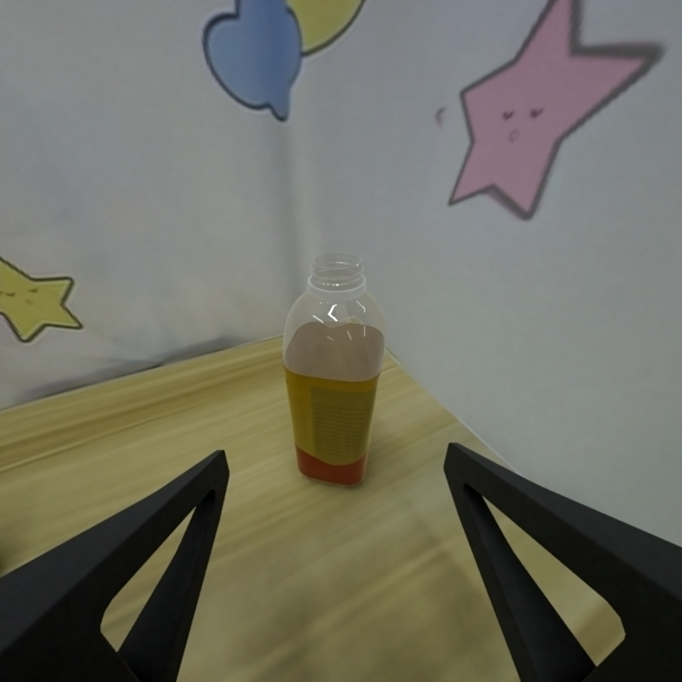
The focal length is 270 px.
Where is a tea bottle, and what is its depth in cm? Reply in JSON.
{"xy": [330, 427], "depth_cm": 16.8}
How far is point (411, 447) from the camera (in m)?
0.24
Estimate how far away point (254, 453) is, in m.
0.25
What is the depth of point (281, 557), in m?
0.18
